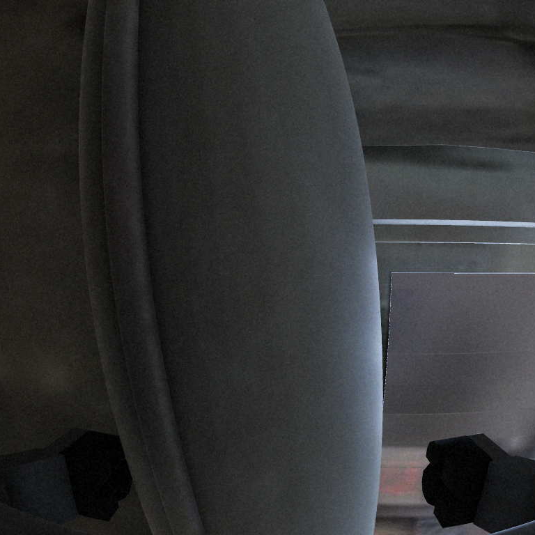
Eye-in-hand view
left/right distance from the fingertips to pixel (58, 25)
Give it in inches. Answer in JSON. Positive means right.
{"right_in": -5.2}
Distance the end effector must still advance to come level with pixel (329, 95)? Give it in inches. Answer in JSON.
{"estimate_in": 0.5}
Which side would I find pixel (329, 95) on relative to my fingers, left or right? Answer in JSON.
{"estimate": "right"}
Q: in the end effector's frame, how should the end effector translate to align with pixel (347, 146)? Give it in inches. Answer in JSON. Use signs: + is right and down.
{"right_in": 0.8, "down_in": -3.5}
